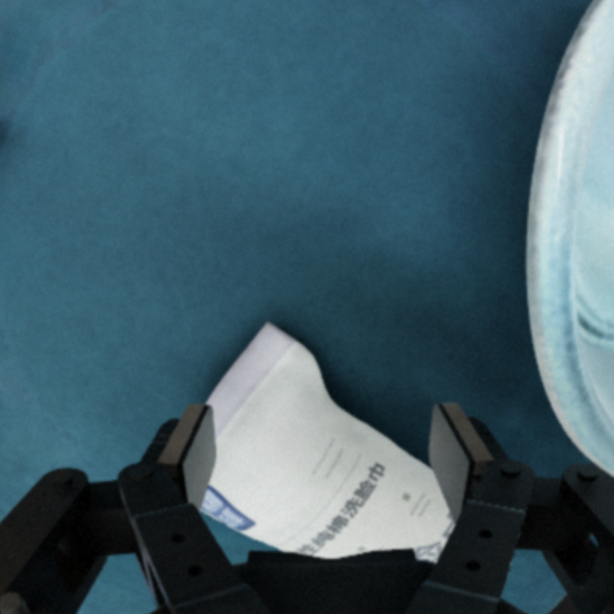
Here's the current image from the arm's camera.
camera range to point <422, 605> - 2.4 inches
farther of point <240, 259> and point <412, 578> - Point <240, 259>
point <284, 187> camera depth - 8.5 inches
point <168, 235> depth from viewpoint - 8.7 inches
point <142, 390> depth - 9.7 inches
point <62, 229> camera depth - 8.6 inches
